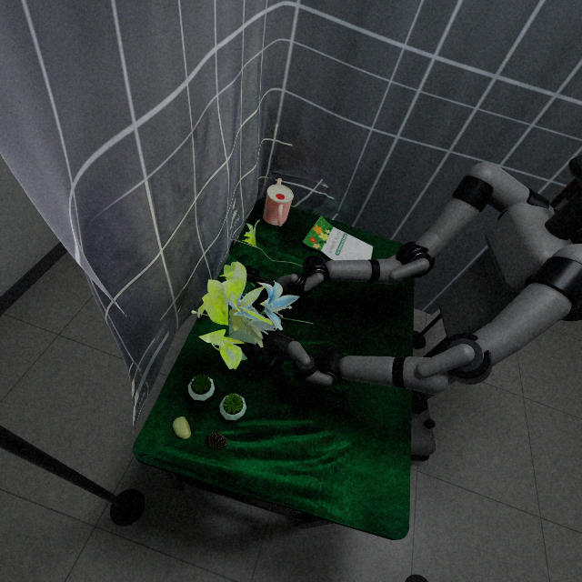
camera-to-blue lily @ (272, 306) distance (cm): 78.9
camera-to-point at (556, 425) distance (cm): 189.5
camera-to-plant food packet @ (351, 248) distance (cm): 128.6
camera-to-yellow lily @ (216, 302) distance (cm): 68.9
